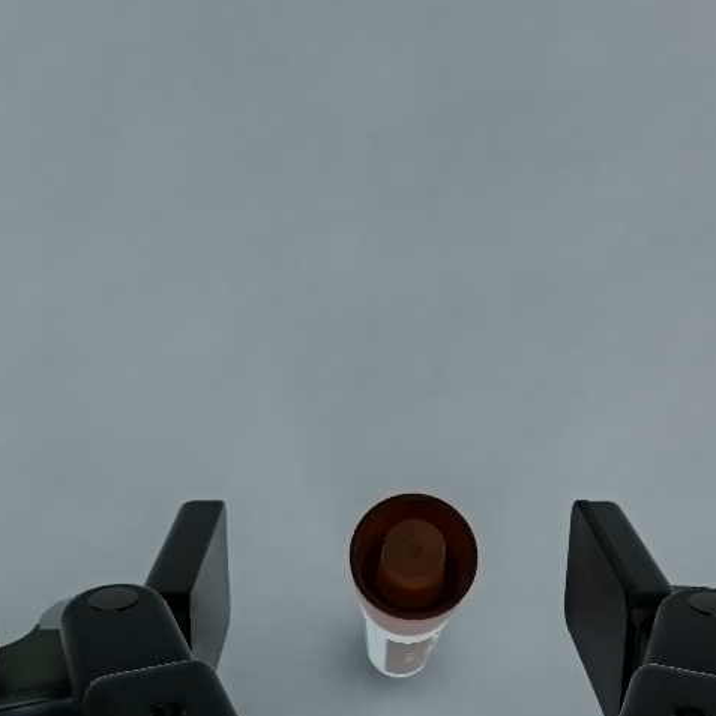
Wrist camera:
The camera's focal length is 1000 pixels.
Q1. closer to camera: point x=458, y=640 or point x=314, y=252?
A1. point x=458, y=640

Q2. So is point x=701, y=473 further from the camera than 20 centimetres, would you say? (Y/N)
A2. Y

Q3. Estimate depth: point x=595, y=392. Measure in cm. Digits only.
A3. 29.0

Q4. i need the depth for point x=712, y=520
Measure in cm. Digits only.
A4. 27.5

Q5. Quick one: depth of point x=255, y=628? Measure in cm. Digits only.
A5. 26.6

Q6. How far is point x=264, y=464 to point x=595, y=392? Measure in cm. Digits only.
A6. 9.8

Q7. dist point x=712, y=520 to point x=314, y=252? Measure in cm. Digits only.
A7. 14.0

